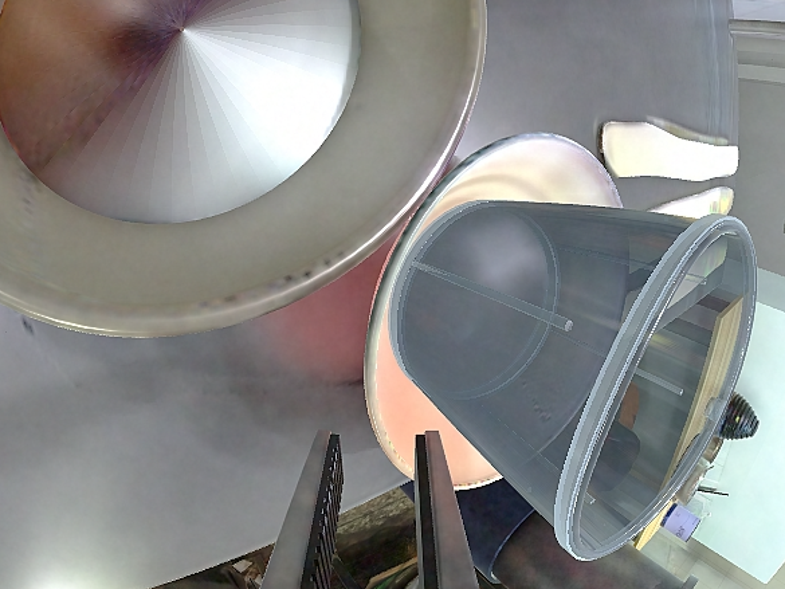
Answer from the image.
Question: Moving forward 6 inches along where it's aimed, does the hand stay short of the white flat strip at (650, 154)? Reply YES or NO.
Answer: YES

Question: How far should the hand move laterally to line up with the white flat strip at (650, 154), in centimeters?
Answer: 28.2 to the right

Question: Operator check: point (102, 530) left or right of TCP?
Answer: left

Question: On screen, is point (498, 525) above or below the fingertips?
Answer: below

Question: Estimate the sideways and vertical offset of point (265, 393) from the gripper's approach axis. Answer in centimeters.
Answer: 7.3 to the left, then 4.2 down

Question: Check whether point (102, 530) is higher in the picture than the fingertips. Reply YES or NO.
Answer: NO

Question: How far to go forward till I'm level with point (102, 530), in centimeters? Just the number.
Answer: 3.5

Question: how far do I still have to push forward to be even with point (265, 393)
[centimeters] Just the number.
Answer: 10.5

